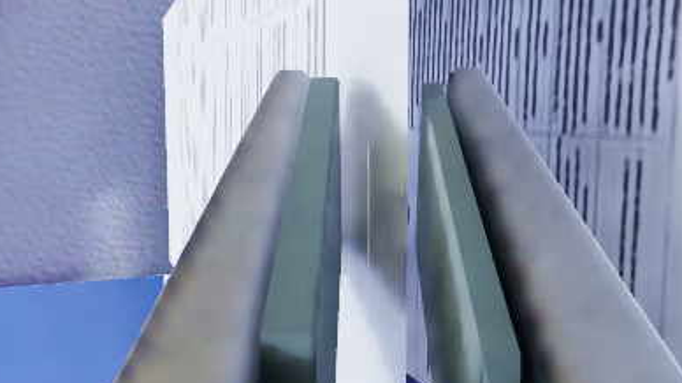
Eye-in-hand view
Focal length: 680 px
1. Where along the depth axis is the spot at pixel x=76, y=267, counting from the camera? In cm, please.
27.8 centimeters
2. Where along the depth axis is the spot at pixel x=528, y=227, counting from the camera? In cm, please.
4.4 centimeters
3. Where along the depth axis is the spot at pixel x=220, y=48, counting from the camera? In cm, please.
15.6 centimeters
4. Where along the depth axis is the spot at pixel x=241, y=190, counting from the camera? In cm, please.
4.9 centimeters
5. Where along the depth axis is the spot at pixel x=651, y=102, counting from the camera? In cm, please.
13.1 centimeters
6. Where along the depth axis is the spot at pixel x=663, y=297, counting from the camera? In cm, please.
12.9 centimeters
